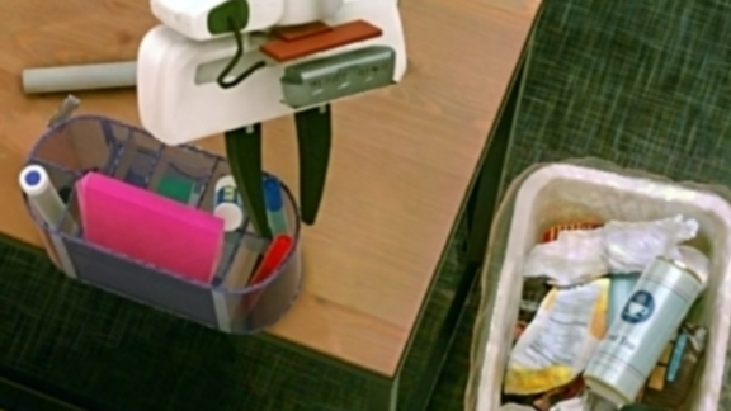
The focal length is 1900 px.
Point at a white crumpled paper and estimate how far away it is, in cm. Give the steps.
Pixel: (638, 247)
Edge pixels: (525, 264), (695, 233)
Apparent size = sqrt((695 - 525)**2 + (264 - 233)**2) = 173 px
Actual size ~ 17.1 cm
Depth = focal length * actual size / apparent size = 1900 * 17.1 / 173 = 187.8 cm
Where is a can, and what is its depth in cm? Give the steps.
Pixel: (650, 308)
Edge pixels: (602, 396), (682, 264)
Apparent size = sqrt((682 - 602)**2 + (396 - 264)**2) = 154 px
Actual size ~ 15.2 cm
Depth = focal length * actual size / apparent size = 1900 * 15.2 / 154 = 187.5 cm
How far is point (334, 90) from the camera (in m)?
1.276
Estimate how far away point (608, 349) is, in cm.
185.0
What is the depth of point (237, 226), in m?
1.423
